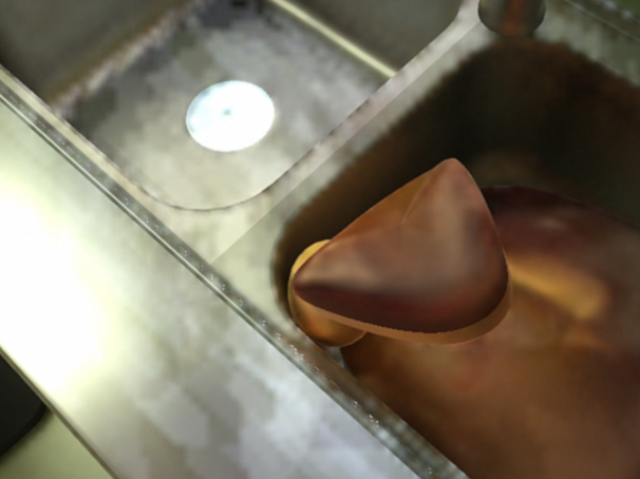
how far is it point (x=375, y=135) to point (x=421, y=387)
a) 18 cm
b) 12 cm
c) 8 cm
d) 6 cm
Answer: a
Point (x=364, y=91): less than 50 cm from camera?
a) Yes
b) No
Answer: b
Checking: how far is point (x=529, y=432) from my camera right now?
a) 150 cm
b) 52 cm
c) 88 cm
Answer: b
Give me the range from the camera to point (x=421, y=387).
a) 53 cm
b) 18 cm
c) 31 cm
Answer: a
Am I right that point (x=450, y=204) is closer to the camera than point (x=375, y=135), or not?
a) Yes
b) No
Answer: a
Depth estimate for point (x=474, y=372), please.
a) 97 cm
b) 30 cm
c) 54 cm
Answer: c
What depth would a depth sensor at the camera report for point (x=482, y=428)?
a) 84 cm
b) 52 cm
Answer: b
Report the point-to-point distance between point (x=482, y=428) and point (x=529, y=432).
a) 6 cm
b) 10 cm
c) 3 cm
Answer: c
